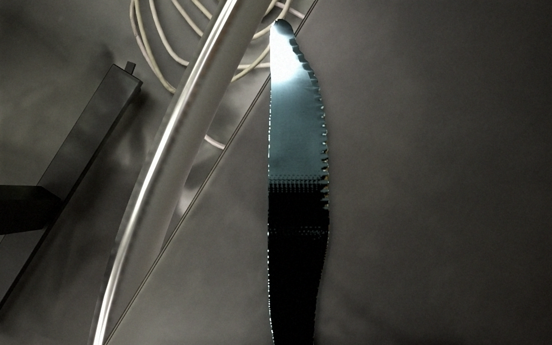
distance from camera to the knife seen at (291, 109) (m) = 0.16
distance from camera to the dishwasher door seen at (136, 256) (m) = 0.25
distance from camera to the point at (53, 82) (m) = 1.05
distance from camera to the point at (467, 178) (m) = 0.16
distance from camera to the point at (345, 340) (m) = 0.16
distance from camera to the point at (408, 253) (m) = 0.16
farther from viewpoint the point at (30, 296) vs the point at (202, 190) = point at (30, 296)
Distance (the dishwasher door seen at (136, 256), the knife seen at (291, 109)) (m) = 0.12
